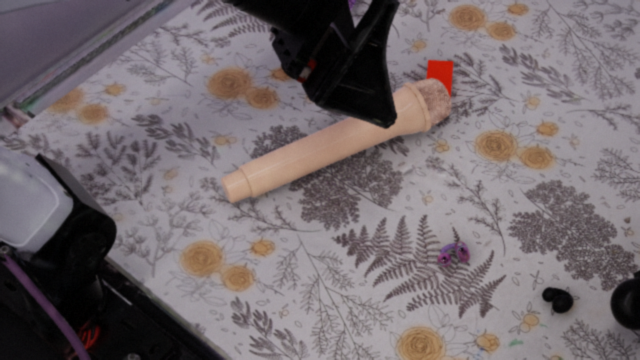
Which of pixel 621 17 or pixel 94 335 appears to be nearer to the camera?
pixel 94 335

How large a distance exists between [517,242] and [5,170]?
465mm

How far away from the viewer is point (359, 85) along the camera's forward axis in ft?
2.941

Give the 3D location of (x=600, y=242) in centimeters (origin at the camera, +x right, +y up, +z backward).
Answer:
(25.3, -5.6, -104.3)

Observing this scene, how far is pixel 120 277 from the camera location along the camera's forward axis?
105.9 cm

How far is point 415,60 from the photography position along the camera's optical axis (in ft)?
3.938

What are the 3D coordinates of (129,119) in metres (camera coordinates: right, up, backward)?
(-0.192, 0.061, -1.167)

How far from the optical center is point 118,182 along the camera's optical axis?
3.657ft

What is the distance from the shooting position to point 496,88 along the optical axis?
1.170 metres

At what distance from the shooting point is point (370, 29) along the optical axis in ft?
2.801

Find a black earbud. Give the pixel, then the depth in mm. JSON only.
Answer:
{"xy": [563, 300], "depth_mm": 986}

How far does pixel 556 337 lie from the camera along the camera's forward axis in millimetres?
982

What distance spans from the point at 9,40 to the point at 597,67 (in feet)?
2.017

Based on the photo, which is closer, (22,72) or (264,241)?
(264,241)

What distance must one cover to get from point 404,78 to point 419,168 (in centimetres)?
12.1

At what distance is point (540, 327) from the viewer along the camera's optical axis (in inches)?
38.94

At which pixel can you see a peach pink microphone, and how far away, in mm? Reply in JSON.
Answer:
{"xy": [318, 148], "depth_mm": 1085}

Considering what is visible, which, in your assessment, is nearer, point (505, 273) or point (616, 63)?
point (505, 273)

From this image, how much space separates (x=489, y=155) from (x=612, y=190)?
0.120 m
